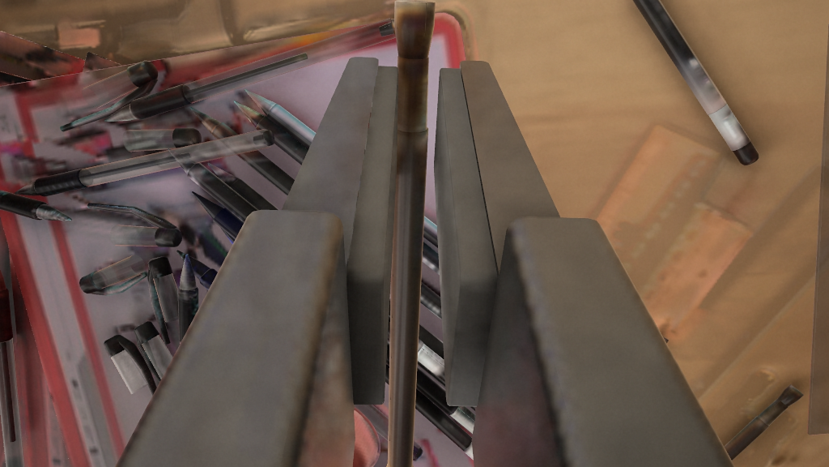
[request] how much do we shift the wrist sideways to center the fingers on the thin dark rod located at (749, 437)
[reply] Close to 140 mm right.
[request] Find: distance between gripper tips and the pen cap located at (164, 285).
[reply] The pen cap located at (164, 285) is 195 mm away.
[request] how much further forward from fingertips to the thin dark rod located at (749, 437)
[reply] Around 51 mm forward.
